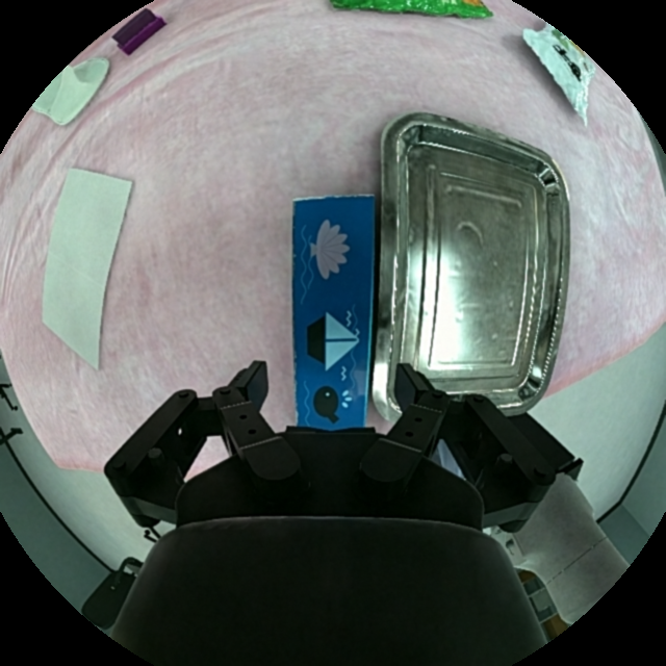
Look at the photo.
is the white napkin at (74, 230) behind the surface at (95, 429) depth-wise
no
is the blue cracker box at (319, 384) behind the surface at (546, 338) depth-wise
no
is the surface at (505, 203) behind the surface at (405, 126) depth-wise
yes
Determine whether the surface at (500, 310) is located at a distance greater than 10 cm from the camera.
yes
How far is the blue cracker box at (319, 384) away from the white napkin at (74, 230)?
32.2 cm
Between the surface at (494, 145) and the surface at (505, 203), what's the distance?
5.2 cm
